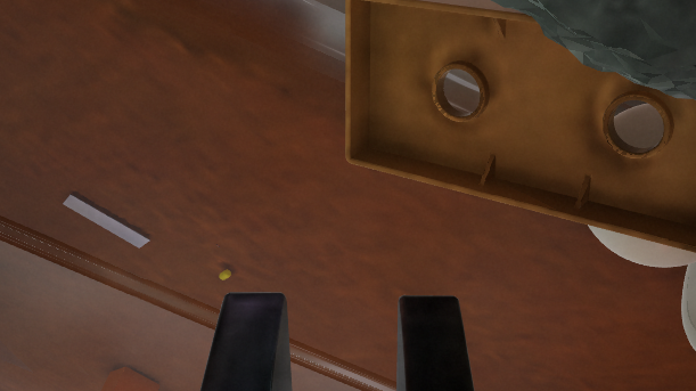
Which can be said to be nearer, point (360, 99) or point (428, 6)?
point (428, 6)

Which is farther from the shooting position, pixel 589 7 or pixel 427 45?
pixel 427 45

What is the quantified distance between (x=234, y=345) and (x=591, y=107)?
0.099 m

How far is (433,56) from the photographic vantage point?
17.5 centimetres

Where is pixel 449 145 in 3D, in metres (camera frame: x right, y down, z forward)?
(0.022, -0.011, 0.180)

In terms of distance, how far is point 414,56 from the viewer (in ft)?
0.584

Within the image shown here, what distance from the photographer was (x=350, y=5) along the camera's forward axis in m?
0.173

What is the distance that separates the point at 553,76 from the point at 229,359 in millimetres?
101

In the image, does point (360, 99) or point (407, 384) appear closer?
point (407, 384)

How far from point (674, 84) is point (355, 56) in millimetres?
92

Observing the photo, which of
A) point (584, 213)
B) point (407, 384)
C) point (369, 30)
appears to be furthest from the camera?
point (369, 30)

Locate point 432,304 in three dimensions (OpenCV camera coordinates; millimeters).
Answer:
(10, 12, 93)

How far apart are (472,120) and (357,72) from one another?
0.091 feet

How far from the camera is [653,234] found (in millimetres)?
153

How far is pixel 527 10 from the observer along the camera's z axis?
9.9 centimetres

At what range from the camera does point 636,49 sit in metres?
0.095

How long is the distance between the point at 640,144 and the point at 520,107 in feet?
0.081

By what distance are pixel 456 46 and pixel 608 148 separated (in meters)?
0.038

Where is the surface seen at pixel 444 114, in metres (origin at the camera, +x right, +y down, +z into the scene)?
(0.021, -0.017, 0.176)

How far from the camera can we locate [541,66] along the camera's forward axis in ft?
0.531

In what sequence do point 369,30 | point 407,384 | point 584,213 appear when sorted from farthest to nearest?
point 369,30 > point 584,213 > point 407,384

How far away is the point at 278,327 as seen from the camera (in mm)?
89

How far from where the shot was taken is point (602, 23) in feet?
0.311
